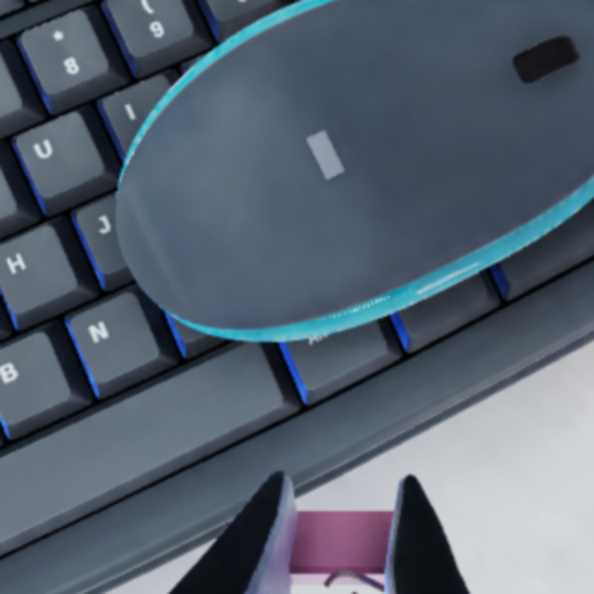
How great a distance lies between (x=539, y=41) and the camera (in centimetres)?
13.9

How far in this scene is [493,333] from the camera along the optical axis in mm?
172

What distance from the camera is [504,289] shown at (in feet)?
0.56

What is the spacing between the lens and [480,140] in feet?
0.44

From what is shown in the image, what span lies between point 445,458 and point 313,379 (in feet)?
0.30

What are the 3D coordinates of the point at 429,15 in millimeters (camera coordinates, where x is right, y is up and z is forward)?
(23, 50, 137)

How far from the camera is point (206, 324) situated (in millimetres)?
149

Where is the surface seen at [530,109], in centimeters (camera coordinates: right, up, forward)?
(4.2, 3.3, 13.8)

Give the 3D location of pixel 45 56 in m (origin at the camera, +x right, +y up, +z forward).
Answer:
(-0.051, 0.051, 0.176)

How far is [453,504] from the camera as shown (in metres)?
0.25

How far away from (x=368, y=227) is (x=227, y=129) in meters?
0.03

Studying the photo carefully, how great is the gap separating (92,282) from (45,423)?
0.03 m

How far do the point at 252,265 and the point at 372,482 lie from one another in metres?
0.13

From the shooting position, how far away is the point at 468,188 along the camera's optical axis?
0.14 metres

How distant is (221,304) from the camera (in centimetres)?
14.5

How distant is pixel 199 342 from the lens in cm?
17.5
